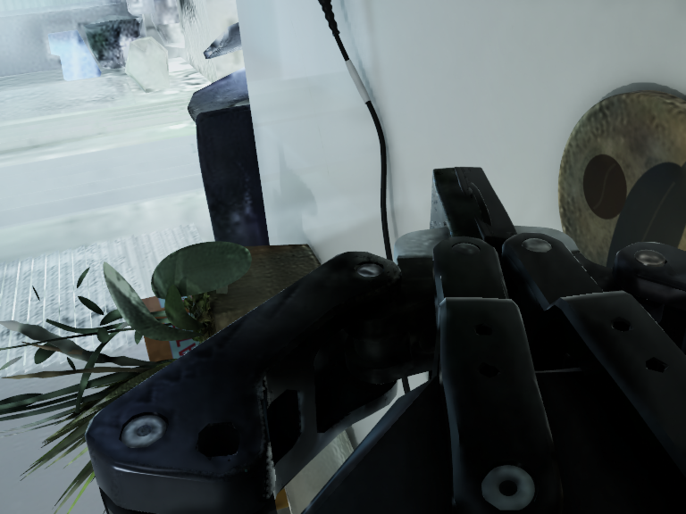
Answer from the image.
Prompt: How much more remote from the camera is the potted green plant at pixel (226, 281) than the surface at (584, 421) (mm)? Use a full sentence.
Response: Measured from the camera, the potted green plant at pixel (226, 281) sits behind the surface at (584, 421) by 604mm.

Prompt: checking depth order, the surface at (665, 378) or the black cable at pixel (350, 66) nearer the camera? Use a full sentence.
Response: For the surface at (665, 378) versus the black cable at pixel (350, 66), closer to the camera is the surface at (665, 378).

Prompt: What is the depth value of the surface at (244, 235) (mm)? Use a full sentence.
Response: The surface at (244, 235) has a depth from the camera of 1329mm.

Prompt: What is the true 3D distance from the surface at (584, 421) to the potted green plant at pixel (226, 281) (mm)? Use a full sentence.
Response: The surface at (584, 421) and the potted green plant at pixel (226, 281) sit about 622mm from each other.

